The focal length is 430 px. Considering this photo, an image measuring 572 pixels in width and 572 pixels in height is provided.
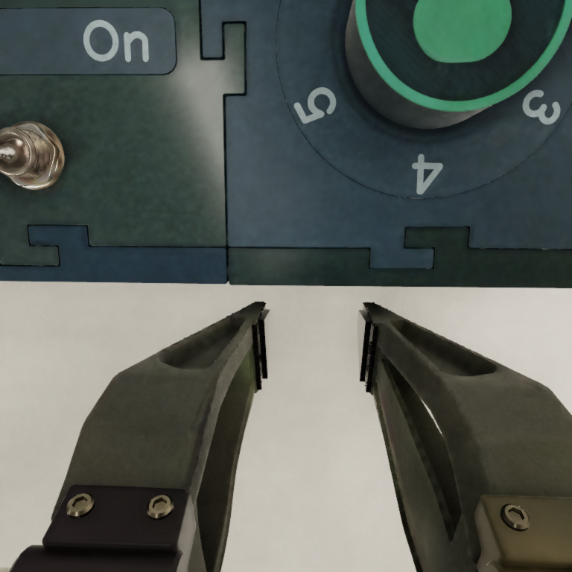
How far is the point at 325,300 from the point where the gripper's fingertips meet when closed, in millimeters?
60

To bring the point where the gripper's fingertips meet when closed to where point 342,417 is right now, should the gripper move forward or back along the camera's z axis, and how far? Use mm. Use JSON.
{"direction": "forward", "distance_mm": 69}

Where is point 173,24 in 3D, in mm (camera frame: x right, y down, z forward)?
(-27, -63, 105)

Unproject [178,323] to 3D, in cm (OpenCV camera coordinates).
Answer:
(-5.0, 1.8, 20.3)

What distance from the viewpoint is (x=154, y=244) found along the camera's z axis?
4.53 inches

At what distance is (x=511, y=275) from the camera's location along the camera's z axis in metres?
0.113

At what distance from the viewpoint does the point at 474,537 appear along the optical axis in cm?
6.6

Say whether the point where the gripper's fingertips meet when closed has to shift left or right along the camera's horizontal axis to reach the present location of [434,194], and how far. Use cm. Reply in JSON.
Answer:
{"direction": "right", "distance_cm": 2.9}

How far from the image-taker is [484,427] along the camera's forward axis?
0.073m

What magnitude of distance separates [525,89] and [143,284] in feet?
0.534

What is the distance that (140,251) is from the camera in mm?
115

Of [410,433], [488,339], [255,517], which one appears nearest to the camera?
[410,433]

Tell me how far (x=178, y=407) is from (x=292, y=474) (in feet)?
0.518

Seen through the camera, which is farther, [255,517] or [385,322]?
[255,517]

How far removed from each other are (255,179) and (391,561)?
21.1cm

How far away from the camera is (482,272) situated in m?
0.114

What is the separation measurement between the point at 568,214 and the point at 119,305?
0.177 metres

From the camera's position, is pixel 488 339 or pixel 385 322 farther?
pixel 488 339

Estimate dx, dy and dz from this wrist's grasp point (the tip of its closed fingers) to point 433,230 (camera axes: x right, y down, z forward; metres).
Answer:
(0.029, -0.029, -0.028)

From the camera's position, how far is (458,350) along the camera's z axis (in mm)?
102

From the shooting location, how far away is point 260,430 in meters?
0.212

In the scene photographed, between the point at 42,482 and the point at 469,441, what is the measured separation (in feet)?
0.744

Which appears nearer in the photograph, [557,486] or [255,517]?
[557,486]

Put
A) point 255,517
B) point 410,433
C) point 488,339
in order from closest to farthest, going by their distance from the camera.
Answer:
point 410,433, point 488,339, point 255,517

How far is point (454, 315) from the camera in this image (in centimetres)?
19.8

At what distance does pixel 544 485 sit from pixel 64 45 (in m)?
0.136

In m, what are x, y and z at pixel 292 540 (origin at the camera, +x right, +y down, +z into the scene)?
(0.003, 0.130, 0.222)
